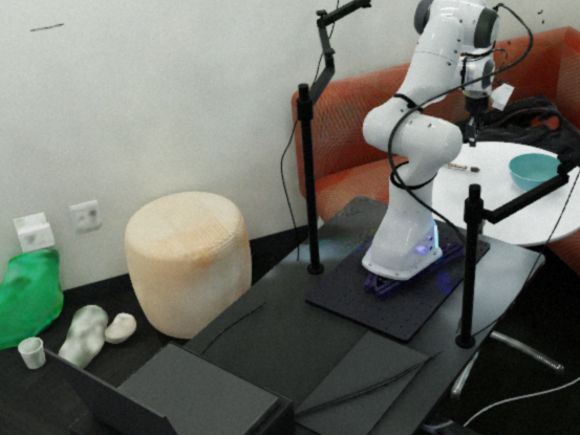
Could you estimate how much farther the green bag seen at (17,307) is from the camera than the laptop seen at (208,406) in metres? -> 1.49 metres
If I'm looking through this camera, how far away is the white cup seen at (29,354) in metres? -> 3.07 metres
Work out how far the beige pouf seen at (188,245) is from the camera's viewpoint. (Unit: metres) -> 2.98 metres
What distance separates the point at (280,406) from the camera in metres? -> 1.70 metres
